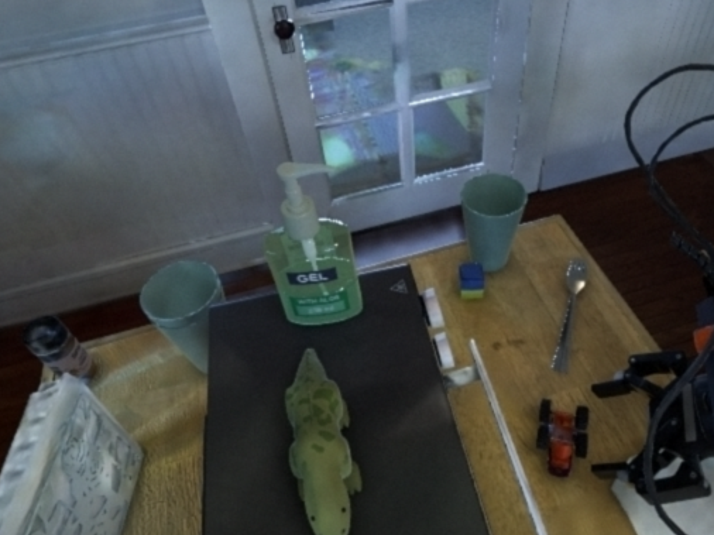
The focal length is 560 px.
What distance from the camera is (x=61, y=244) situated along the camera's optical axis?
188.3 centimetres

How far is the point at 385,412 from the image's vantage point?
18.23 inches

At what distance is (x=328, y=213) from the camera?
2.046 meters

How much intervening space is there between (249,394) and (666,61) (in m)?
2.069

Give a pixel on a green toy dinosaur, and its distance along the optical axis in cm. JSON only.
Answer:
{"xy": [329, 487], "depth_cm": 38.2}

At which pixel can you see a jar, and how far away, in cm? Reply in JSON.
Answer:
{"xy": [51, 340], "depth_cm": 69.4}

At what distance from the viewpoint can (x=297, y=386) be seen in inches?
17.01

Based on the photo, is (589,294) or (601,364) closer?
(601,364)

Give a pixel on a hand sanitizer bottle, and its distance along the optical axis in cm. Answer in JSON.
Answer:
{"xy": [305, 280], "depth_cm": 47.5}

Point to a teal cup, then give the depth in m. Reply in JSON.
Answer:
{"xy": [490, 232], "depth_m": 0.733}

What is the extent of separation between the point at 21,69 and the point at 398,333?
1.410 m

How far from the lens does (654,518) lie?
56.5 cm

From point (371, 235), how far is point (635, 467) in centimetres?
169.8

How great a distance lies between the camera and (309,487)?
0.386 m

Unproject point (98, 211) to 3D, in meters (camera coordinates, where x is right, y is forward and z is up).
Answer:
(-0.811, 1.823, 0.179)

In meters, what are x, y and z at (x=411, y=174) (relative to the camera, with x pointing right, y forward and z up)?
(0.200, 2.016, 0.340)

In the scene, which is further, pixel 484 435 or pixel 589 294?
pixel 589 294

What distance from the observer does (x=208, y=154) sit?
1.768 meters

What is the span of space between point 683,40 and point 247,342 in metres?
2.044

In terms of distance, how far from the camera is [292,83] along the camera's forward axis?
1657 millimetres

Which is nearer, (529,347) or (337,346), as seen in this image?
(337,346)
